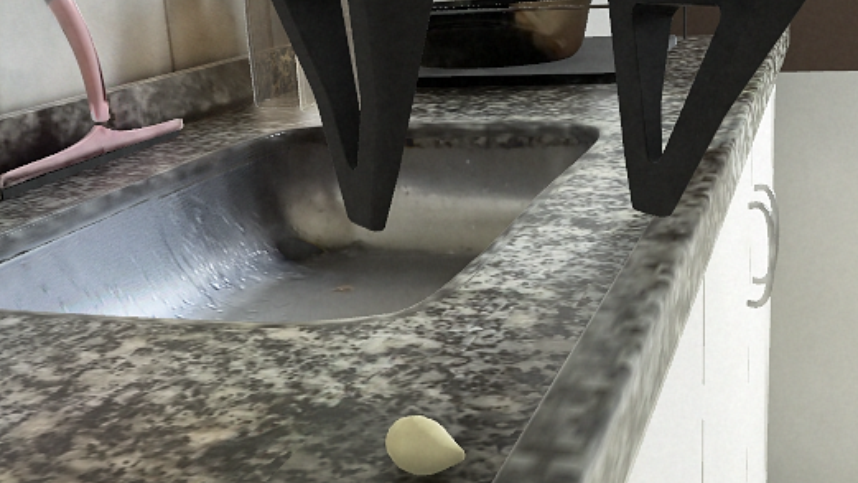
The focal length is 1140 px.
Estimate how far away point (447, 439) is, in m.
0.374
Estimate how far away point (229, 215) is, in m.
1.020
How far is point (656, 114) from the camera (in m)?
0.331
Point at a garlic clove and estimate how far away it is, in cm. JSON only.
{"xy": [422, 452], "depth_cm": 37.2}
